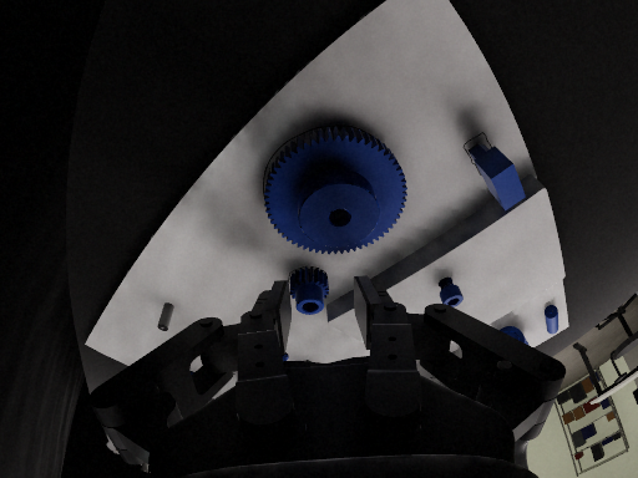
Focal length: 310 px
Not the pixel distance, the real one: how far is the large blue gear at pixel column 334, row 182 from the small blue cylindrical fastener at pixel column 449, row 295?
about 93 millimetres
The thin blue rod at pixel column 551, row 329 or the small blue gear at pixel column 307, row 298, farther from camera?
the thin blue rod
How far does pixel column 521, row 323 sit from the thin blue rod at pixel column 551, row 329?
about 40 millimetres
